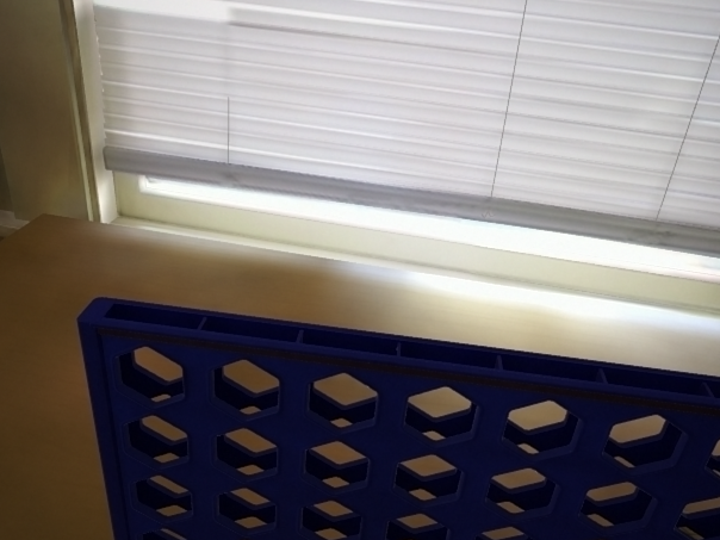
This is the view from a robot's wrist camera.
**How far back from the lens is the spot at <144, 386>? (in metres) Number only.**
0.240

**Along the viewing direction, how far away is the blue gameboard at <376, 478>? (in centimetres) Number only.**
23.5

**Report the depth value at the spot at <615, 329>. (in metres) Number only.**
0.691

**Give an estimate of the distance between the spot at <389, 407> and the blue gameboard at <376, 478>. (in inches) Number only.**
1.4

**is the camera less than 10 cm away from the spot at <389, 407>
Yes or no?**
no

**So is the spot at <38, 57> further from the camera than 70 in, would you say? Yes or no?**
no

